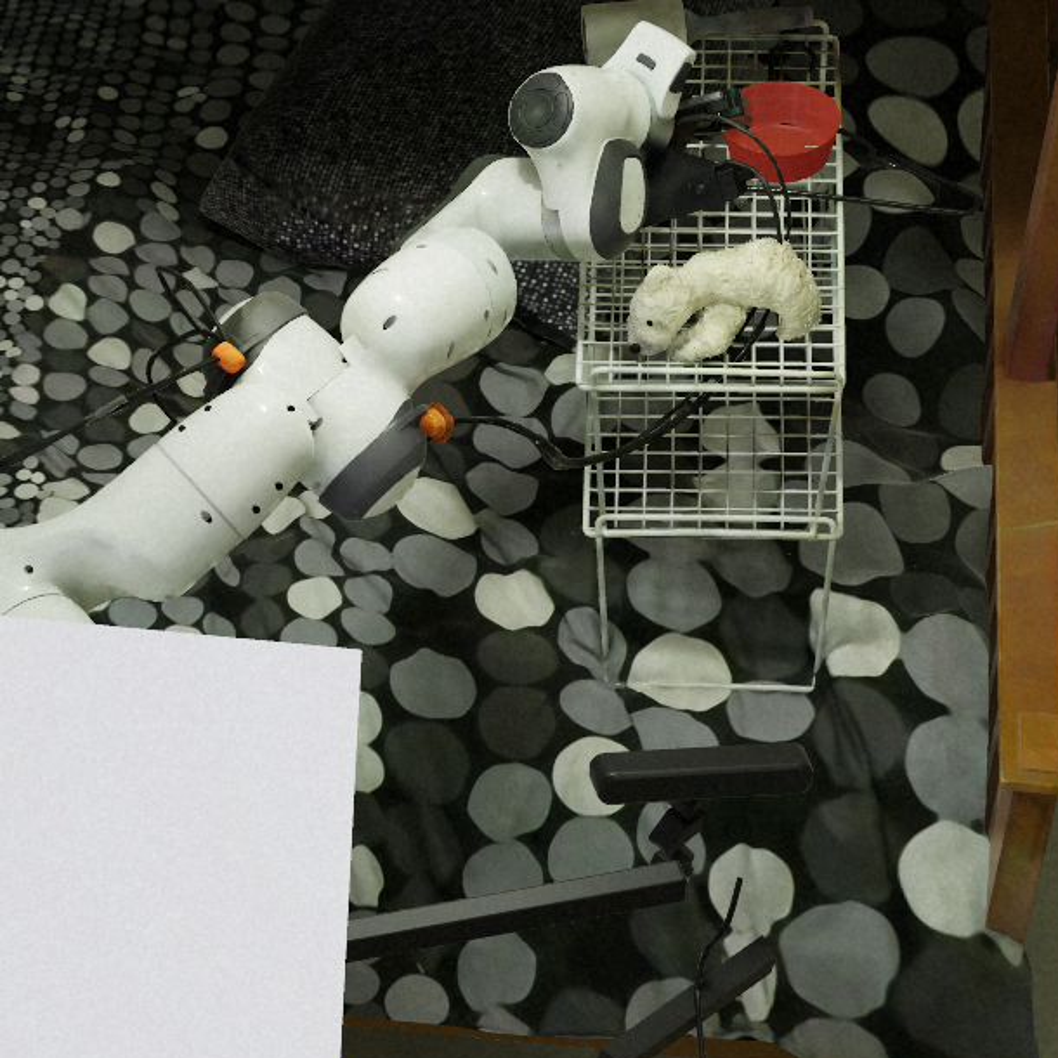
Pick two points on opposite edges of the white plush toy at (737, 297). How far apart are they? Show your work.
Real size ≈ 17.8 cm
Endpoints: (627, 323), (813, 280)
Size in pixels = sqrt((813 - 627)^2 + (323 - 280)^2) = 191 px
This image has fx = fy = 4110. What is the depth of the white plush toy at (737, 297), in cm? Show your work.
Distance from the camera = focal length * real size / size in pixels = 4110 * 17.8 / 191 = 383.0 cm
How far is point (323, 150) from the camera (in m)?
4.399
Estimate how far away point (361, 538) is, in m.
4.136
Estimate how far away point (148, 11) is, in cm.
472.9
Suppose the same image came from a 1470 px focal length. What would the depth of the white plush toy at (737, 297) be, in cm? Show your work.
Distance from the camera = focal length * real size / size in pixels = 1470 * 17.8 / 191 = 137.0 cm
